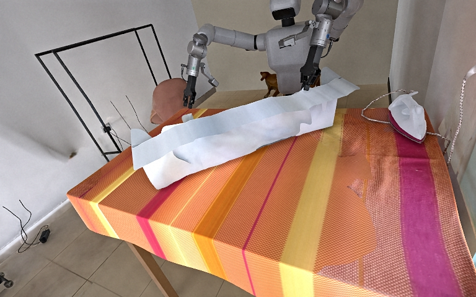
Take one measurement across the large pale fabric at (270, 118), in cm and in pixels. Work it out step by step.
Real span ≈ 72.4 cm
Edge pixels: (133, 163), (350, 93)
Apparent span = √((350 − 133)² + (163 − 93)²) = 228 px
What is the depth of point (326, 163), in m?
0.835
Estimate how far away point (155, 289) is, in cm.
161.7
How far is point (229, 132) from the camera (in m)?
0.876
